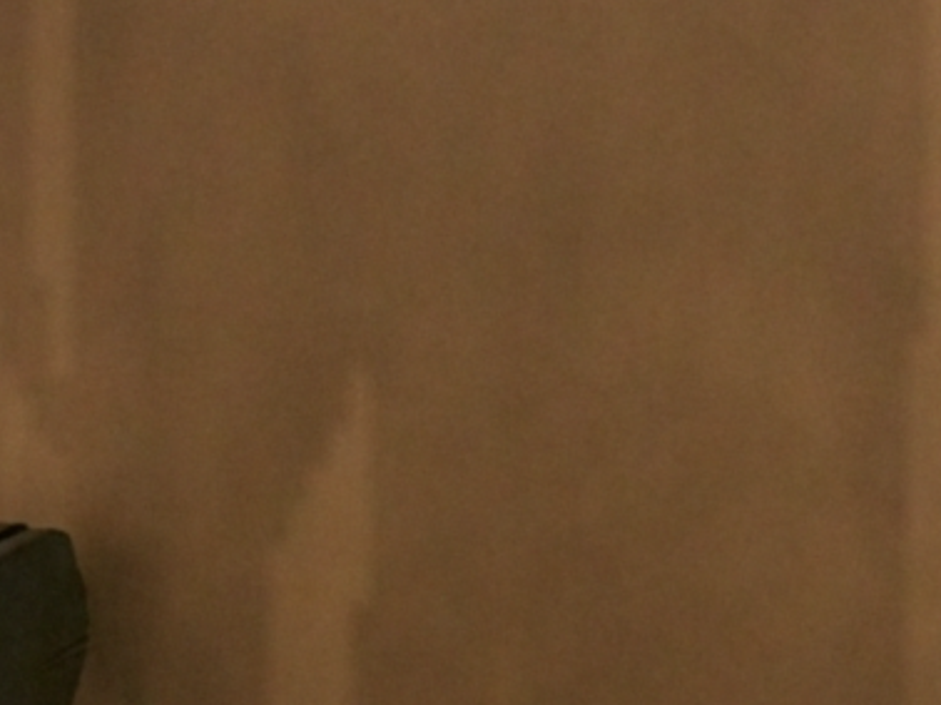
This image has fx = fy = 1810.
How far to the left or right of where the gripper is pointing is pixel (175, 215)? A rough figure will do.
Left 4 centimetres.

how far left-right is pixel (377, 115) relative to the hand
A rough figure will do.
Left 2 centimetres.

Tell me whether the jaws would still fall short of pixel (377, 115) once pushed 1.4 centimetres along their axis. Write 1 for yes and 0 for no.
1

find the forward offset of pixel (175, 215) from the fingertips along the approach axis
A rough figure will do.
3 centimetres.

